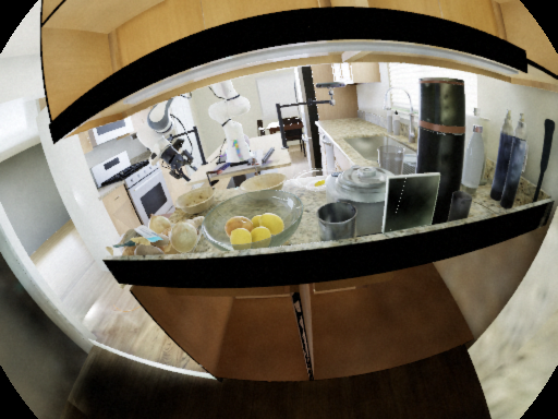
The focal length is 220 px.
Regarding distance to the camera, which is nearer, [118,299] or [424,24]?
[424,24]

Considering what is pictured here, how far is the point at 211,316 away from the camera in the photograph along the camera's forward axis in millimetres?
1090

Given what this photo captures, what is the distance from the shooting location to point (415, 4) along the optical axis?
0.374 meters

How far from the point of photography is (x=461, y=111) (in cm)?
38.3

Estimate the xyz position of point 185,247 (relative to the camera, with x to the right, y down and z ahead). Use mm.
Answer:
(-277, 112, 607)

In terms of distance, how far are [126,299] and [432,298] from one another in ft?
8.384

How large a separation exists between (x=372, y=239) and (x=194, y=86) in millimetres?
623

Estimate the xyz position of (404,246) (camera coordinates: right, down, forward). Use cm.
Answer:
(27.6, 8.0, 42.3)

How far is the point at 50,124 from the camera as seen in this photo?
31.0 centimetres

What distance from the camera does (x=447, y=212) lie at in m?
0.518

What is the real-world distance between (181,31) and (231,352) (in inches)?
59.25

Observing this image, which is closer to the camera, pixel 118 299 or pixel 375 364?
pixel 375 364

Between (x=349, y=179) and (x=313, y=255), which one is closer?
(x=313, y=255)

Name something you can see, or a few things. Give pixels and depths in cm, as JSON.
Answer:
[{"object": "beige bowl", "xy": [187, 200], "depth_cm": 99.2}, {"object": "steel cup", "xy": [342, 224], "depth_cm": 44.1}, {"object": "yellow onion", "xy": [185, 238], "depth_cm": 60.2}, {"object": "bottle", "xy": [469, 187], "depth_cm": 64.1}]

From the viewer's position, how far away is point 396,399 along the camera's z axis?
2.367ft

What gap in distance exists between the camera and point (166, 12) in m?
0.429

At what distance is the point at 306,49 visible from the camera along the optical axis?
11.67 inches

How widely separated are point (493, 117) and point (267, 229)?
1101 mm
